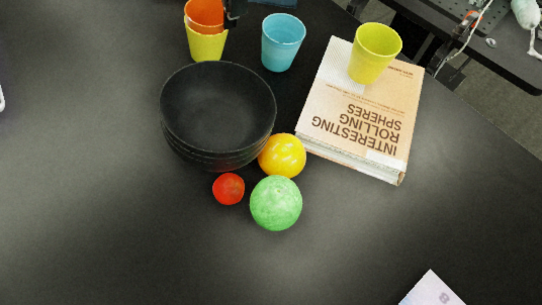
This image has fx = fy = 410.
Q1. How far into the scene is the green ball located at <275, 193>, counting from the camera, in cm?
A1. 55.7

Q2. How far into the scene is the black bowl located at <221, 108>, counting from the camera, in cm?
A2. 66.6

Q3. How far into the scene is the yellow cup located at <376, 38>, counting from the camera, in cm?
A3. 71.7

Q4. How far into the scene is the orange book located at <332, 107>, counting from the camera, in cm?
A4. 69.6

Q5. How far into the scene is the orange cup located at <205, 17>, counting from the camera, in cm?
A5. 73.3

